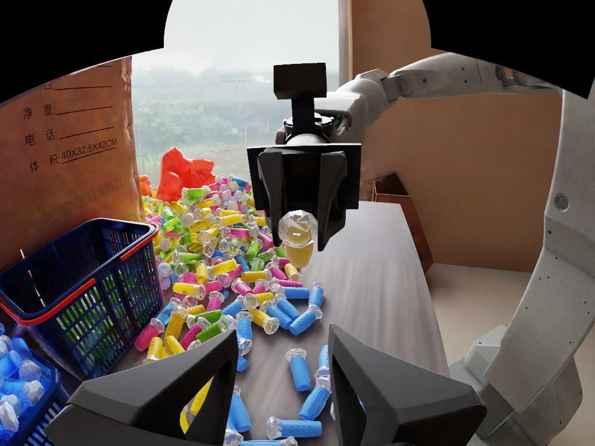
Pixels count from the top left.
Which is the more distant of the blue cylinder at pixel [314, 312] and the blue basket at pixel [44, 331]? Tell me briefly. The blue cylinder is farther.
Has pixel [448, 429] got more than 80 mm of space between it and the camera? no
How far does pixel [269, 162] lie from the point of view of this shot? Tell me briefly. About 205 mm from the camera.
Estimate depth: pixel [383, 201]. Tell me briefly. Close to 1626 mm.
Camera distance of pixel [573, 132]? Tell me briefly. About 263 mm from the camera.
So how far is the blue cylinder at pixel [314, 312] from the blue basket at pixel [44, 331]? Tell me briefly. My estimate is 354 mm.
